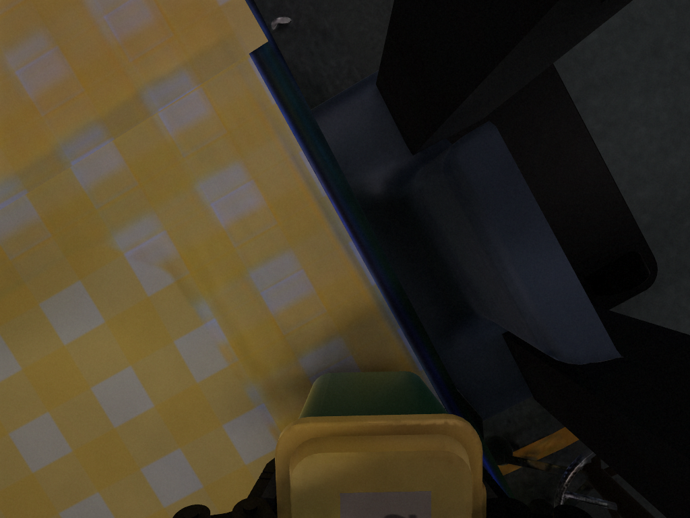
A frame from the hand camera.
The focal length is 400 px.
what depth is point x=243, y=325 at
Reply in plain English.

220 millimetres.

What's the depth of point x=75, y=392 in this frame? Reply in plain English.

Somewhere near 224 millimetres.

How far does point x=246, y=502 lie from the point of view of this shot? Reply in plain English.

138 millimetres or so.

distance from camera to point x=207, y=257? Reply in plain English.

It's roughly 217 millimetres from the lens.

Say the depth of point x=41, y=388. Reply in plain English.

The depth is 224 millimetres.

